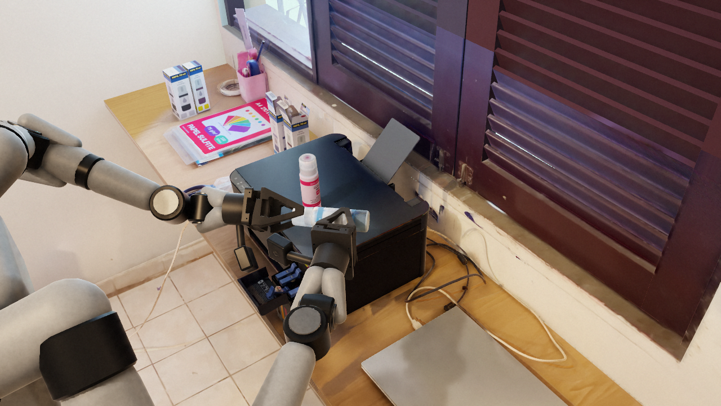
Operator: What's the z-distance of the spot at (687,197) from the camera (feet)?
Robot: 3.0
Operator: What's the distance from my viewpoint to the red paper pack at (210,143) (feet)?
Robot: 5.8
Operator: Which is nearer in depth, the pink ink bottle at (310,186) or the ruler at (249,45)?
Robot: pink ink bottle
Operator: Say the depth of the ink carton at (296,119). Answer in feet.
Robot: 5.2
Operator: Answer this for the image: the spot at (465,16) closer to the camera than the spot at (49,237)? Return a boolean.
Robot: True
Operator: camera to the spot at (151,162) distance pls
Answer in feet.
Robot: 5.7
